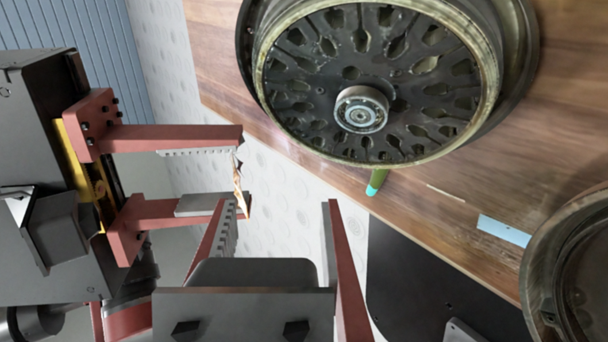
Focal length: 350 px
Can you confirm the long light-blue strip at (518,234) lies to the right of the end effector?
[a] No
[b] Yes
b
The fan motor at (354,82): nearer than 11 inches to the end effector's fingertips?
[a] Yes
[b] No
a
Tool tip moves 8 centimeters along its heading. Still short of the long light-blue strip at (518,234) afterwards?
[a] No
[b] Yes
b
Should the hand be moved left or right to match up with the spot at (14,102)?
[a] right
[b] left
b
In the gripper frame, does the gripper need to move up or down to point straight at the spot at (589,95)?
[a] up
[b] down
a
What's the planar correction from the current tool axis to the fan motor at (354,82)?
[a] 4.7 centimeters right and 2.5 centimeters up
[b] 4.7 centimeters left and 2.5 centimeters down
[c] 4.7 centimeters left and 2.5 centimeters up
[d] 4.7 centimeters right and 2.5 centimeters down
a
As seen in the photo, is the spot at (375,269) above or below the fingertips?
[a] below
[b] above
a
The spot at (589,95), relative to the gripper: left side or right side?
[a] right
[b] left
a
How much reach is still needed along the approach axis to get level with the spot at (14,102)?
2.3 centimeters.
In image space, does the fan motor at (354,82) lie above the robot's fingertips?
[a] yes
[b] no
a
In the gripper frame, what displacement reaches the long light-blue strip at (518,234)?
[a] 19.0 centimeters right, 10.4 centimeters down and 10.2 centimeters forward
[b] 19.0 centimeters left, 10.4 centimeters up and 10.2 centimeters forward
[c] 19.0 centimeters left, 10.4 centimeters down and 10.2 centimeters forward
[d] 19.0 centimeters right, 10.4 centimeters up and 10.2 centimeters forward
a
